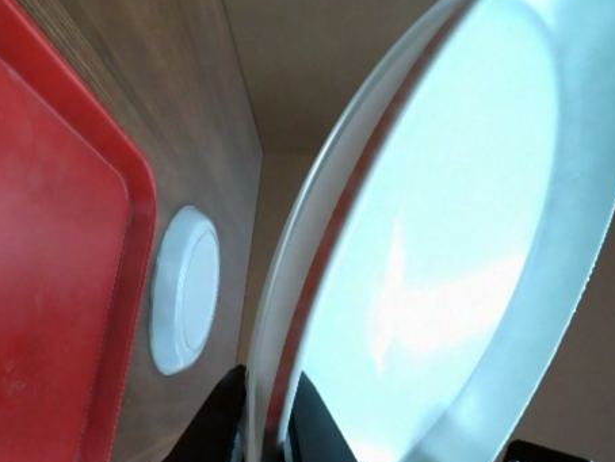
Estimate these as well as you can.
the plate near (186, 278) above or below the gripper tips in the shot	above
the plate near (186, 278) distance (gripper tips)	327 millimetres
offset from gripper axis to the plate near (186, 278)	left: 80 millimetres; down: 142 millimetres
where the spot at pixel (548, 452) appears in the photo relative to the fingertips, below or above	below
